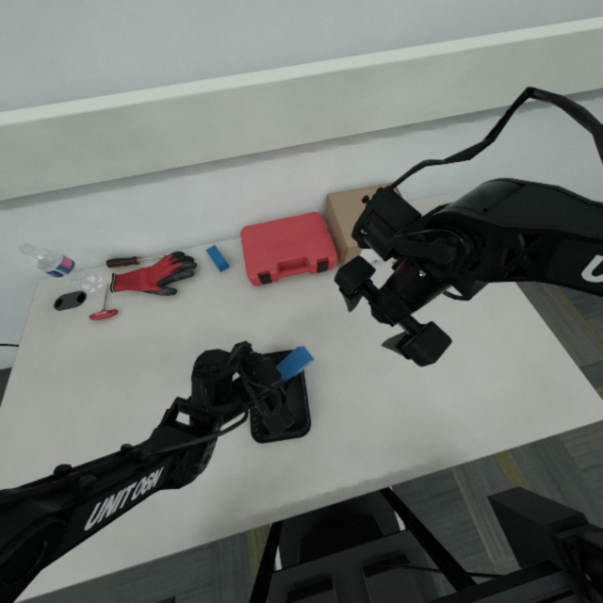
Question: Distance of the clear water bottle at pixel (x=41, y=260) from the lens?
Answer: ~0.569 metres

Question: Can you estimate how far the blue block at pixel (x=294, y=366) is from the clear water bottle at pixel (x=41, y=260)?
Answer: ~0.715 metres

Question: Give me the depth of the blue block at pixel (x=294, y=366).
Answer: ~0.470 metres

